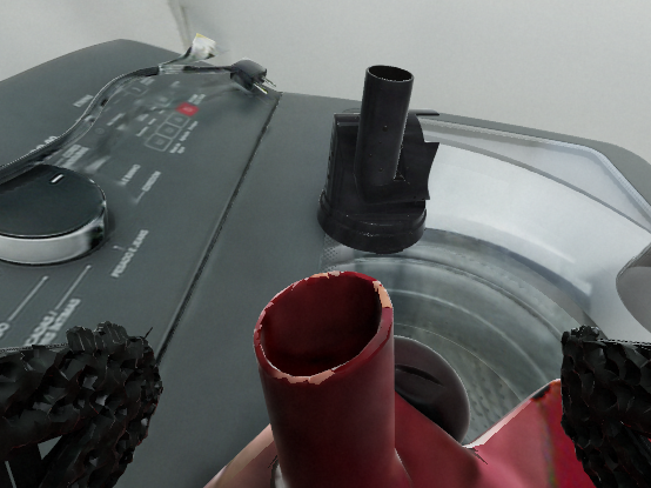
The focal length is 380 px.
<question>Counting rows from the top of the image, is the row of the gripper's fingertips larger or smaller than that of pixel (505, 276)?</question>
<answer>Larger.</answer>
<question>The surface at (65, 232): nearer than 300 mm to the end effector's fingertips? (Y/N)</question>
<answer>Y.</answer>
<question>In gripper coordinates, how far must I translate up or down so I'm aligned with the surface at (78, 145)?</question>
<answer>Up by 55 mm.</answer>
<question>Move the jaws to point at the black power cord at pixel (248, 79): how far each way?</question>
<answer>Left by 122 mm, up by 131 mm.</answer>
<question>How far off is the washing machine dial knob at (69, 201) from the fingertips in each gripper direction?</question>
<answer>Left by 165 mm, up by 21 mm, forward by 150 mm.</answer>
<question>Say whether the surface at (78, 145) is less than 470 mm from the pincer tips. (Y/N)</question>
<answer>Y.</answer>
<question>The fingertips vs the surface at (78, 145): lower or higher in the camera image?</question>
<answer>Lower.</answer>
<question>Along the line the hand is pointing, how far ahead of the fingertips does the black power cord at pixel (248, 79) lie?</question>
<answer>389 mm.</answer>
